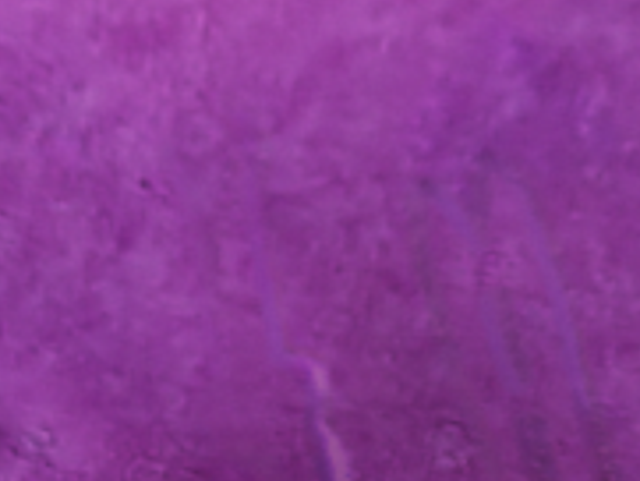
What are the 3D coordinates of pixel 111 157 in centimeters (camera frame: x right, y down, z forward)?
(-4.5, -1.7, 12.3)

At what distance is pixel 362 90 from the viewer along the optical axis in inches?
4.90

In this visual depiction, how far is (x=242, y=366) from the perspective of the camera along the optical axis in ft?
0.45

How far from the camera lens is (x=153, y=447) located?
0.465 feet

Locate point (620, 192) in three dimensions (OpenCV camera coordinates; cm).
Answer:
(6.1, -0.9, 13.6)

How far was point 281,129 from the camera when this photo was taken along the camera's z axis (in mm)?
125

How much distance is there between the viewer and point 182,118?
0.12m

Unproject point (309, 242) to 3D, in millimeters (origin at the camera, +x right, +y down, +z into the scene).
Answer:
(-4, 1, 132)

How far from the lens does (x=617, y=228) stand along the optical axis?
13.8cm

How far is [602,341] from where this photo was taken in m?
0.14

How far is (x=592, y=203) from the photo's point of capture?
0.14m

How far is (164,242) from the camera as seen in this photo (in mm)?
129
